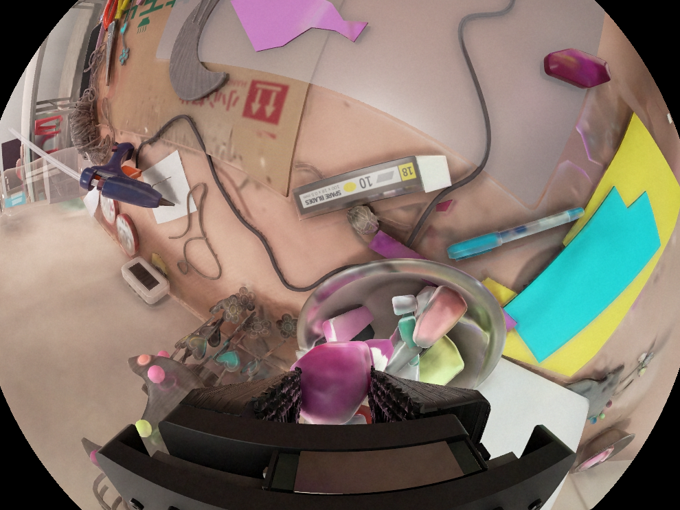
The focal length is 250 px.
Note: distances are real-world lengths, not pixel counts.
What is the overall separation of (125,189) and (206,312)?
0.664ft

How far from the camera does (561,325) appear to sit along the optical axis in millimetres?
173

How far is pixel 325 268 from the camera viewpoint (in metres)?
0.228

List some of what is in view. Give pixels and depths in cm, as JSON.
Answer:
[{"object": "cyan sheet", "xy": [560, 309], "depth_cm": 16.8}, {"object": "purple sheet", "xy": [263, 12], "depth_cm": 13.4}]

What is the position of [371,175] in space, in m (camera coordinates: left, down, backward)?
(-0.023, -0.057, -0.173)

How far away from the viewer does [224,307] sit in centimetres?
22.1

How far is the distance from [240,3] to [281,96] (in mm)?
117

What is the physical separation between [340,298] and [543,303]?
0.189m

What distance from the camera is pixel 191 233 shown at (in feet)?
0.862

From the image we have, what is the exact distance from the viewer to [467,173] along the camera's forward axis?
161mm

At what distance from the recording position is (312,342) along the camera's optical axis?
206 millimetres

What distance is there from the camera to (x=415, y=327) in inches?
6.88

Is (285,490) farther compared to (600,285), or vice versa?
(600,285)

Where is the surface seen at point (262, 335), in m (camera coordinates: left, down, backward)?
(0.073, 0.076, -0.221)

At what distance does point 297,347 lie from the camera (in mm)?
286

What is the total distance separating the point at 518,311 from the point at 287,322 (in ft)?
0.769

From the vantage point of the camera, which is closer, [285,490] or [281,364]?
[285,490]

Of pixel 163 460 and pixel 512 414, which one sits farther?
pixel 512 414
